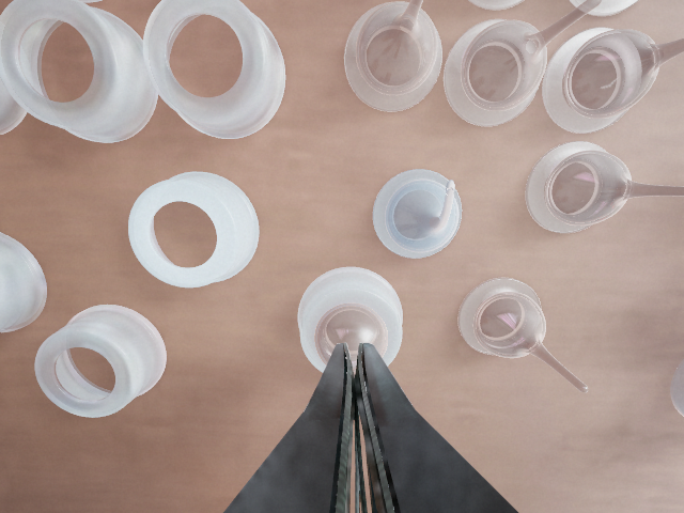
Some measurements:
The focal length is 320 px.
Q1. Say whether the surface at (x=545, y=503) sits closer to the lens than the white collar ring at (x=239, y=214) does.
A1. no

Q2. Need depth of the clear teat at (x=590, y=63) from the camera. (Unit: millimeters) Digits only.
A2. 104

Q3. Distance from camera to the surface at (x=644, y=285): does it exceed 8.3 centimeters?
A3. yes

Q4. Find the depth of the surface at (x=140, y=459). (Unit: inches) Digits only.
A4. 6

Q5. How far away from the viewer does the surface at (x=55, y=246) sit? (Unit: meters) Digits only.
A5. 0.13

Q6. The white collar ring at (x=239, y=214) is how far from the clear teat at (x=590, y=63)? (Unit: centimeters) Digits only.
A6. 13

